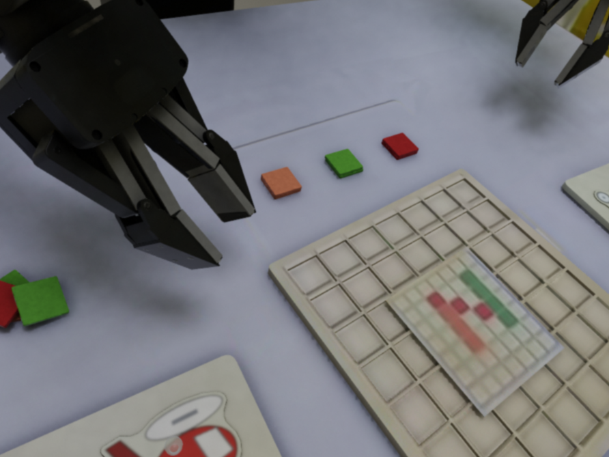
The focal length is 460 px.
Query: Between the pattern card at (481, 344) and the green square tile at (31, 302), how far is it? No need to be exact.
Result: 0.29 meters
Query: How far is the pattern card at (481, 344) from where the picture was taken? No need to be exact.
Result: 0.31 meters
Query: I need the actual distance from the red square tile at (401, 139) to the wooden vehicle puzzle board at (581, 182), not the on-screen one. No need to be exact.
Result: 0.18 meters
